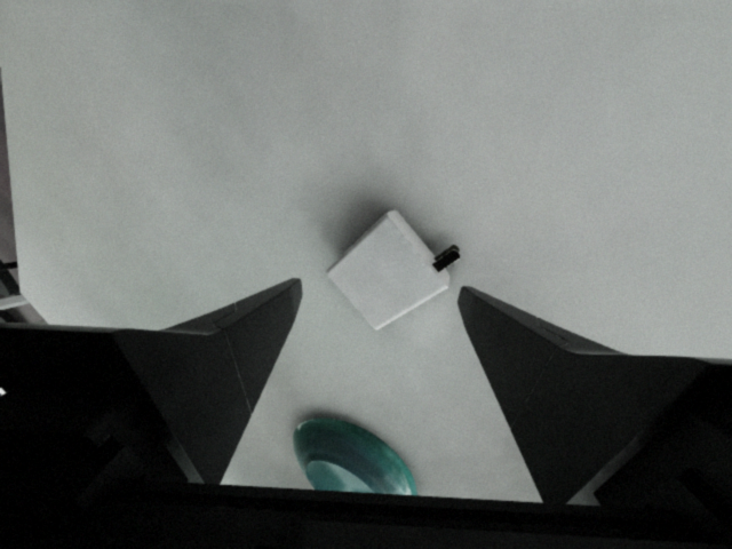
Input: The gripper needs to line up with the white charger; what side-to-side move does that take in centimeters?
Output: right: 1.5
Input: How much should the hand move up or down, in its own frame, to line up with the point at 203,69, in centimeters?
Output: up: 12.3
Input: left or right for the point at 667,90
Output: right
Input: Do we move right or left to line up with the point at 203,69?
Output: left
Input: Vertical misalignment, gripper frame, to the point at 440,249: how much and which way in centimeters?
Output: up: 0.7
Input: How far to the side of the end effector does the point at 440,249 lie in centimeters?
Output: right: 4.2
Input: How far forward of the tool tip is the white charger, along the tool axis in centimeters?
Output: 2.6
